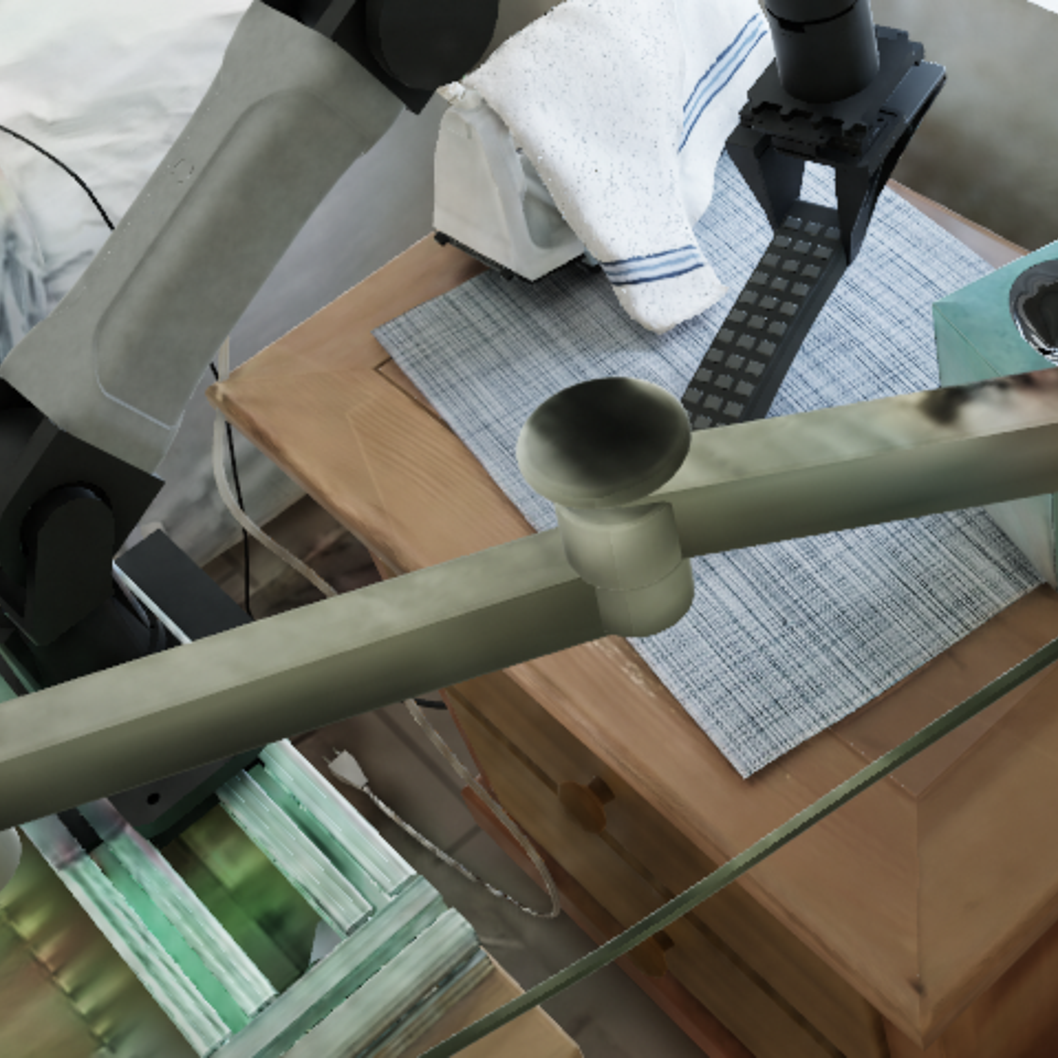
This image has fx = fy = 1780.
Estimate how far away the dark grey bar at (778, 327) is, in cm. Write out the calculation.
True size ≈ 4.7 cm
Endpoints: (734, 303), (803, 341)
Apparent size = √((803 - 734)² + (341 - 303)²) = 79 px
Depth = focal length · true size / apparent size = 1780 · 4.7 / 79 = 105.9 cm
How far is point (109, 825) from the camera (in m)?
0.79
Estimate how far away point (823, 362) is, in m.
1.09
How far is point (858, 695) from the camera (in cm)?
92.8
